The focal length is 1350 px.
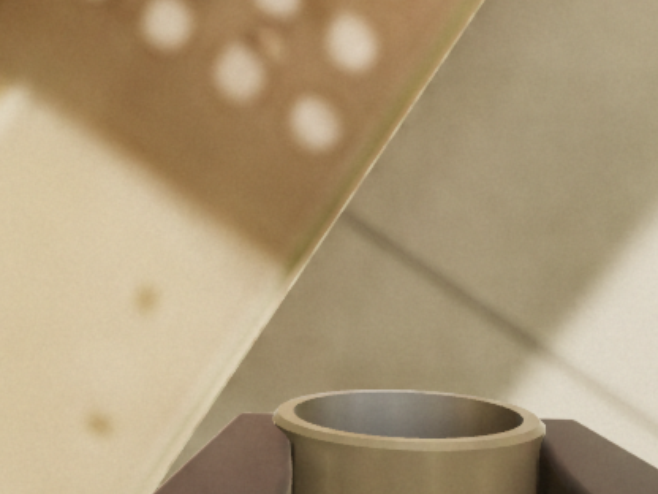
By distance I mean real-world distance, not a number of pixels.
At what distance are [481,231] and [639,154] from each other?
33 millimetres

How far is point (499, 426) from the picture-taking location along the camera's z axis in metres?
0.112

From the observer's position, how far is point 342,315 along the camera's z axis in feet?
0.869

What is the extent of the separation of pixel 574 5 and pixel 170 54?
0.093 m

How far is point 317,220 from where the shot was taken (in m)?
0.200

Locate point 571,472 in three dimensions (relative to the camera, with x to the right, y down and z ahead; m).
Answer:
(0.017, 0.016, 0.096)

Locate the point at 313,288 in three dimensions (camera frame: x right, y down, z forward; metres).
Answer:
(-0.003, 0.008, 0.265)

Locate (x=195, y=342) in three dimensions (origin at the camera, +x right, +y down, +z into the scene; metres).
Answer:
(-0.020, 0.014, 0.202)

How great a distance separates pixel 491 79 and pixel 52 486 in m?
0.115

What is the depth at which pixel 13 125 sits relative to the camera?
0.203 meters

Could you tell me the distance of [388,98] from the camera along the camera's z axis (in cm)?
19.9

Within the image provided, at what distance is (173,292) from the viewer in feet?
0.664

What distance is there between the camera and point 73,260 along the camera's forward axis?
203 millimetres

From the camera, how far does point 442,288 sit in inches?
10.36

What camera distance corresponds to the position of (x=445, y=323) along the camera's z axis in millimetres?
263
